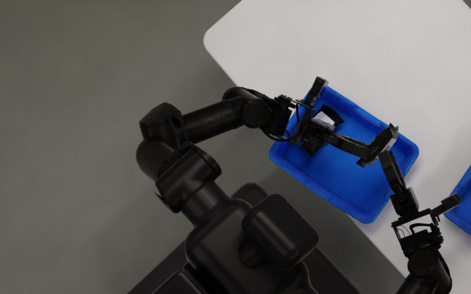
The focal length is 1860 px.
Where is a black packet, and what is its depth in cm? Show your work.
Pixel: (382, 144)
Opposite edges: (360, 166), (398, 125)
Apparent size = √((398 − 360)² + (166 − 125)²) = 56 px
Actual size ≈ 13.6 cm
Distance = focal length × actual size ÷ apparent size = 1860 × 13.6 ÷ 56 = 451.7 cm
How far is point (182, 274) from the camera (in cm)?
390.9
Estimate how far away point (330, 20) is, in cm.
480.1
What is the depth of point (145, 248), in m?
5.546
